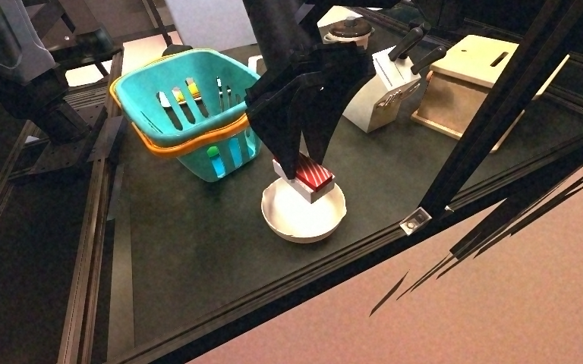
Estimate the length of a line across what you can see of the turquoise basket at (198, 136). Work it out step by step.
Actual span ≈ 24.0 cm
Opposite edges: (165, 56), (241, 166)
Apparent span = sqrt((241 - 165)^2 + (166 - 56)^2) = 134 px
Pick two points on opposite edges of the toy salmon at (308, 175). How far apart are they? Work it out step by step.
Actual span ≈ 2.7 cm
Opposite edges: (303, 183), (317, 163)
Apparent span = sqrt((317 - 303)^2 + (183 - 163)^2) = 24 px
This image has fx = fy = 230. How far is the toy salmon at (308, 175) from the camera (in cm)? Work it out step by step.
Depth = focal length * actual span / apparent span = 230 * 2.7 / 24 = 25.9 cm
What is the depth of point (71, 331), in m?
0.261
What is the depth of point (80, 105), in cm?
60.6
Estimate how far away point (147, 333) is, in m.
0.266
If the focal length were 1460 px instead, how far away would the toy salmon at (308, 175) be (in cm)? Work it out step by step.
Depth = focal length * actual span / apparent span = 1460 * 2.7 / 24 = 164.3 cm
